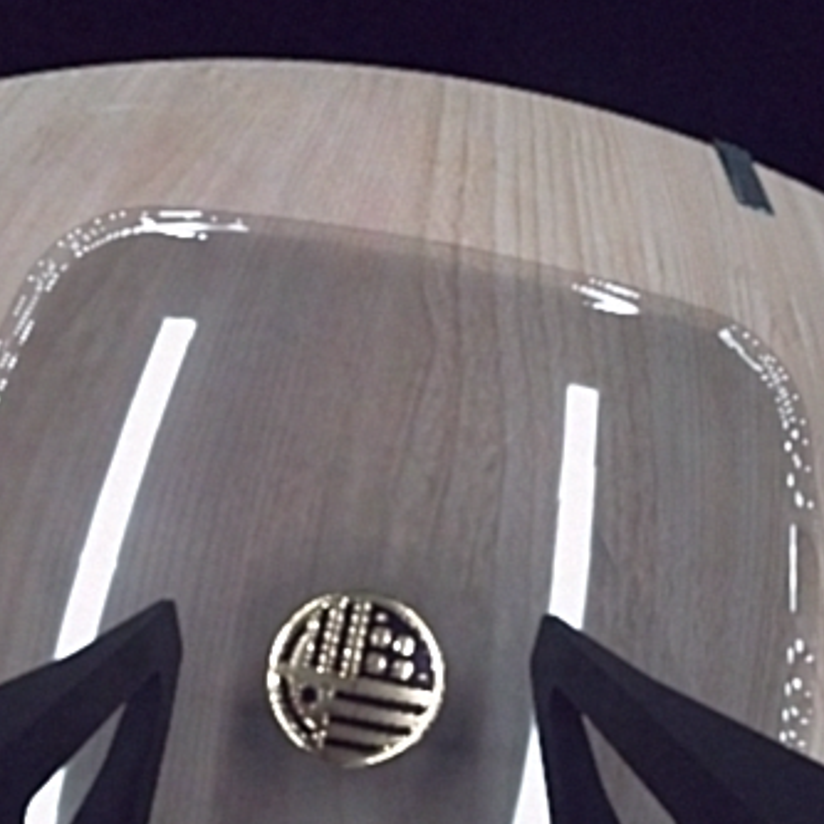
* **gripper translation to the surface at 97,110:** Left by 115 millimeters / up by 127 millimeters / forward by 169 millimeters
